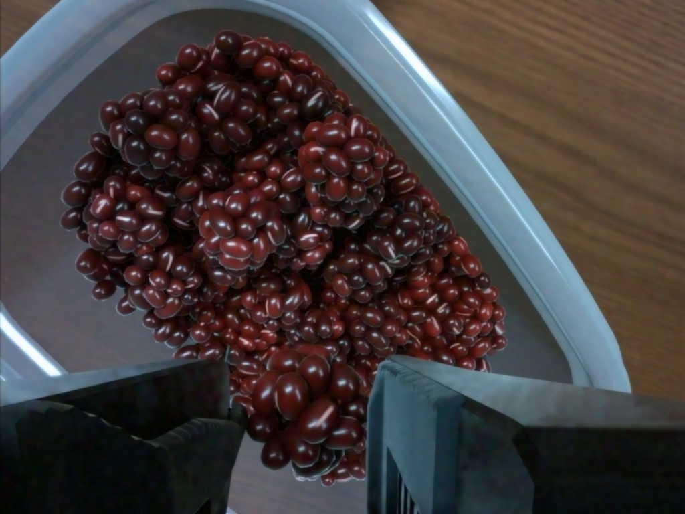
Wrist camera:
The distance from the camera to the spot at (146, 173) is 0.136 m.
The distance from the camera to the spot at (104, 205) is 0.142 m.
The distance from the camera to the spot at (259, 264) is 0.144 m.
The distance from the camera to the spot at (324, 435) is 0.083 m.
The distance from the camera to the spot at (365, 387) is 0.181 m.
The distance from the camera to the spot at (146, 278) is 0.154 m.
